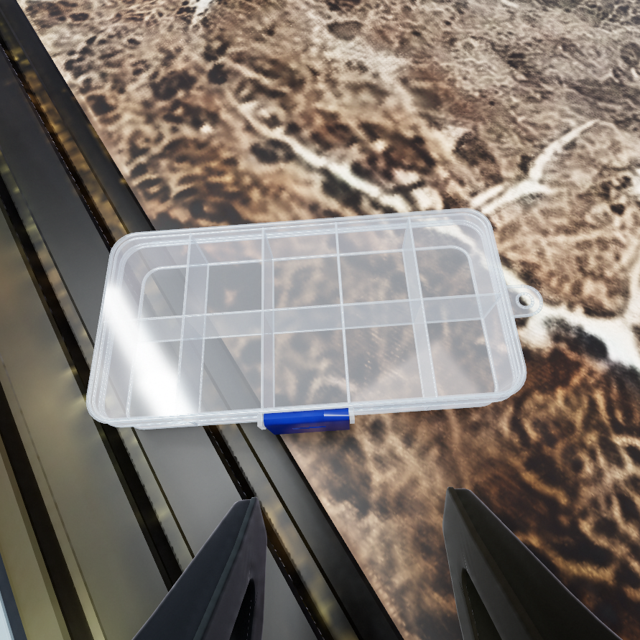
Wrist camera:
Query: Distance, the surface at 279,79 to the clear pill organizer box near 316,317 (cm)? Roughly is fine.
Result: 14 cm
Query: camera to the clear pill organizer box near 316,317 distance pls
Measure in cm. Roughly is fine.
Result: 13 cm
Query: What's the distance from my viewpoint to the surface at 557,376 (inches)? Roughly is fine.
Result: 6 in
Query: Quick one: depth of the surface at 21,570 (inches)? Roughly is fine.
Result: 5 in
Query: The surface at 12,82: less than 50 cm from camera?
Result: Yep
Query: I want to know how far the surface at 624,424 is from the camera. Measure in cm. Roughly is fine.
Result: 13 cm
